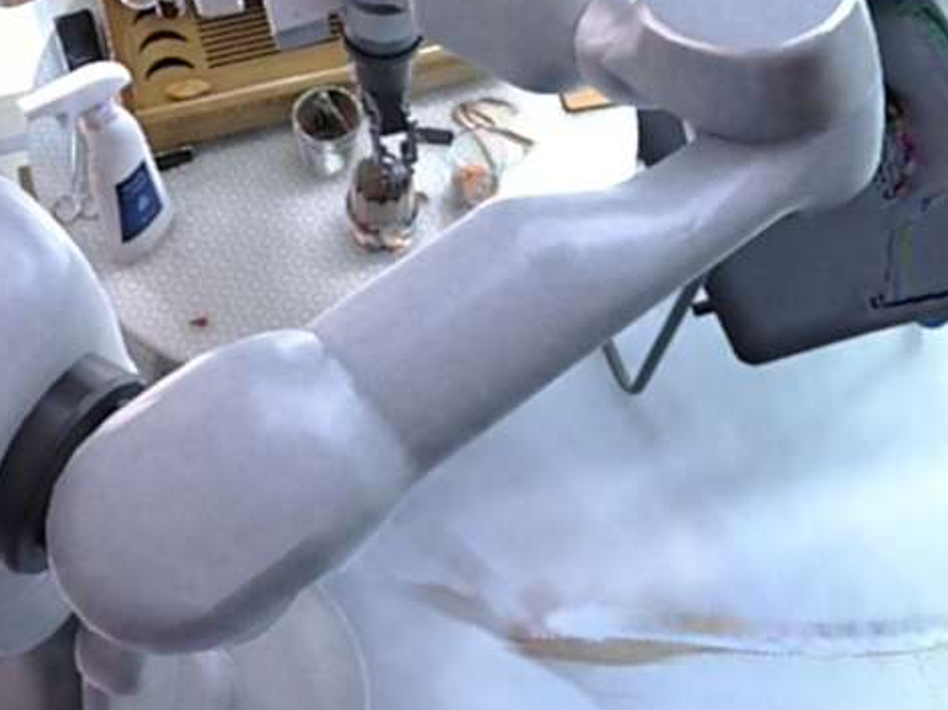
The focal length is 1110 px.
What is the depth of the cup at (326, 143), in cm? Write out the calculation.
Real size ≈ 9.3 cm
Opposite edges: (326, 87), (326, 175)
Size in the image = 175 - 87 = 88 px
Depth = focal length × real size / size in the image = 1110 × 9.3 / 88 = 117.3 cm
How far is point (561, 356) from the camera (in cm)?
49.5
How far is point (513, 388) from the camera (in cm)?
48.9
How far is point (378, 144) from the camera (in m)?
0.95
